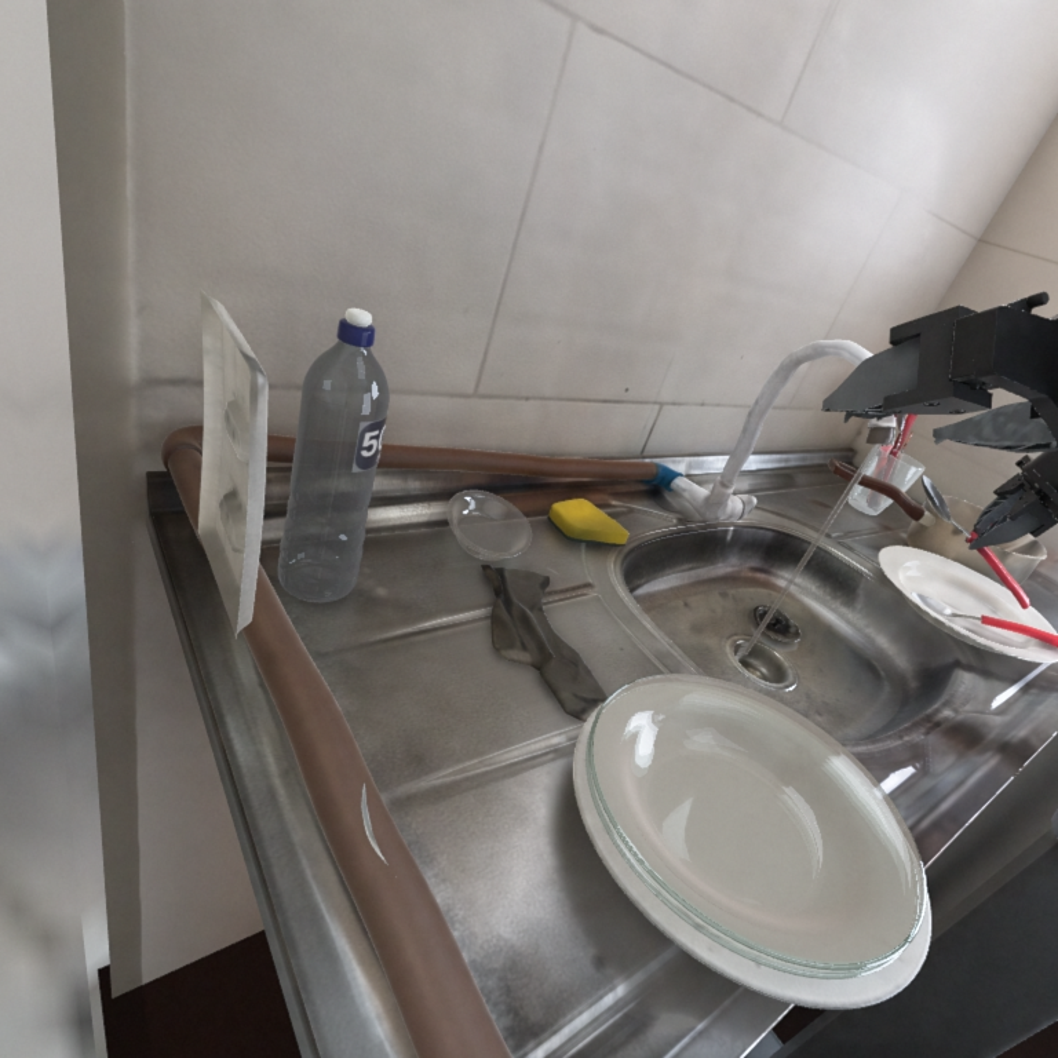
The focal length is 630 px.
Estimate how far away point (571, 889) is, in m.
0.375
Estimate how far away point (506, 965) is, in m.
0.330
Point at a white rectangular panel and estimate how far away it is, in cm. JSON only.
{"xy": [236, 559], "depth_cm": 29.7}
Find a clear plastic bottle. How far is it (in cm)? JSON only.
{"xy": [329, 434], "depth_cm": 43.5}
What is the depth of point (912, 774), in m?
0.558
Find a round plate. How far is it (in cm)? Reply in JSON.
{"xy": [758, 852], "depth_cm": 40.2}
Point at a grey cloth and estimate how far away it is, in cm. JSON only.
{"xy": [513, 638], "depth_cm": 53.5}
